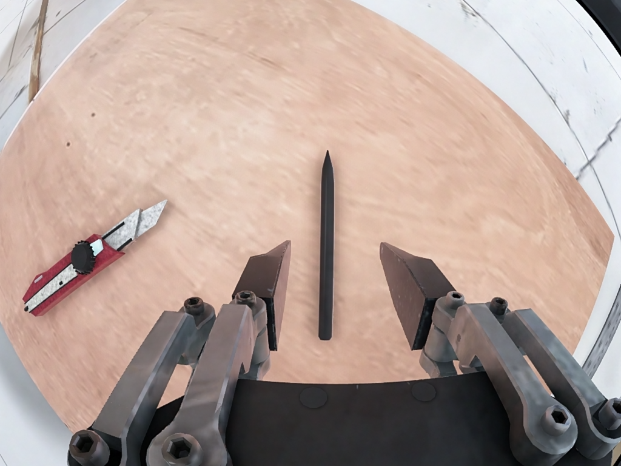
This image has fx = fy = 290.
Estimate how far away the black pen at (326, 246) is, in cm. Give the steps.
Real span: about 12.3 cm
Edge pixels: (325, 340), (328, 150)
Span in the image = sqrt((328 - 325)^2 + (340 - 150)^2) = 190 px
Depth = focal length * real span / span in the image = 290 * 12.3 / 190 = 18.8 cm
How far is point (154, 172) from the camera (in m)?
0.193
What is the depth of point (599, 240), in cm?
18.4
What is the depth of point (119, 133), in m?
0.199
